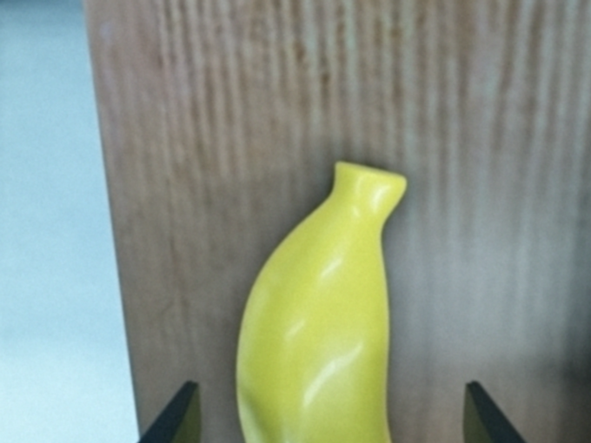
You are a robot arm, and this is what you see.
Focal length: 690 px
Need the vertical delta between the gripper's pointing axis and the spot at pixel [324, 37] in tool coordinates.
Just 7.5 cm up.
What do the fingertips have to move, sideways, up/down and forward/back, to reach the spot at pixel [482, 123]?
3.4 cm right, 5.6 cm up and 2.7 cm forward.
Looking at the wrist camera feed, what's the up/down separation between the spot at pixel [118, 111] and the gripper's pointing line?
Around 5.9 cm up, I think.
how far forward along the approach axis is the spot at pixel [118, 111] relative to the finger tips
Close to 2.9 cm.
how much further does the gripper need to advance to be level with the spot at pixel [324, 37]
Looks like 2.8 cm.
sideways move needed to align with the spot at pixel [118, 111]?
Estimate: 4.9 cm left.
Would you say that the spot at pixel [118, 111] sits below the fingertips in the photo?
No.
